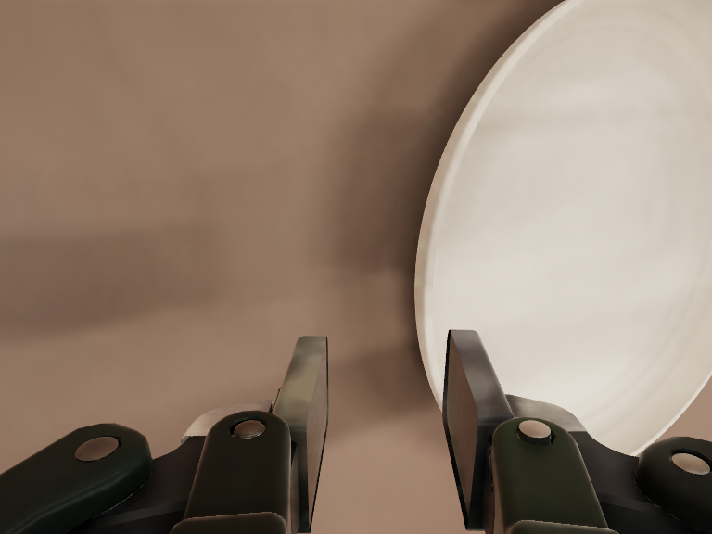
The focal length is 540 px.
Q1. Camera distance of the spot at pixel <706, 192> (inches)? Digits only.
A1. 10.0

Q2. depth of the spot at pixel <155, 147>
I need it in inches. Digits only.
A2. 5.8

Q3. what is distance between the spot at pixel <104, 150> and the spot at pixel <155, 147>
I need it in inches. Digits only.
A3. 0.5

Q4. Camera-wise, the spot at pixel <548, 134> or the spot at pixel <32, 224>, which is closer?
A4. spot at pixel <32, 224>

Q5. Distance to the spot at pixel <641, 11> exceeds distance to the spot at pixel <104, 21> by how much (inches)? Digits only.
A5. 2.4

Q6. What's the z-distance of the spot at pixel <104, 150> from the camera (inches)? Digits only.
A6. 5.6

